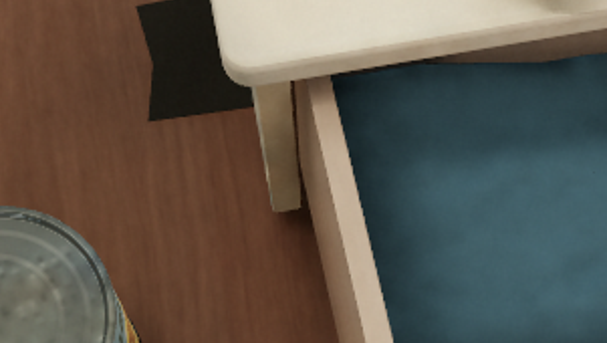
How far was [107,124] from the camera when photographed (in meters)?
0.392

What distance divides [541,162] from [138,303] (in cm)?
12.5

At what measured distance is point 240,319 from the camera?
0.363m

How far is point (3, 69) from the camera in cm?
40.2

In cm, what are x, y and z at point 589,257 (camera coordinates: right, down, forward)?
(7.5, 2.2, 31.9)

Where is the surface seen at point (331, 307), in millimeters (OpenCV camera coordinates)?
(8, 40, 362)

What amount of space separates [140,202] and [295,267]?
5.2 centimetres

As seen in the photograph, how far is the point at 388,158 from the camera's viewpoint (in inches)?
12.71

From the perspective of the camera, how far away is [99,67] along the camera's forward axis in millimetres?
401

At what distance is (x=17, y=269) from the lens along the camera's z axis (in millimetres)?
317

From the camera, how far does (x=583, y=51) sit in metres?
0.340

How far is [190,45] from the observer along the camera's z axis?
403 mm

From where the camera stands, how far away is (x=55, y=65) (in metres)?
0.402

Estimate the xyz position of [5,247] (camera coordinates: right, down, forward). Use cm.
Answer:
(-7.5, 1.9, 31.9)
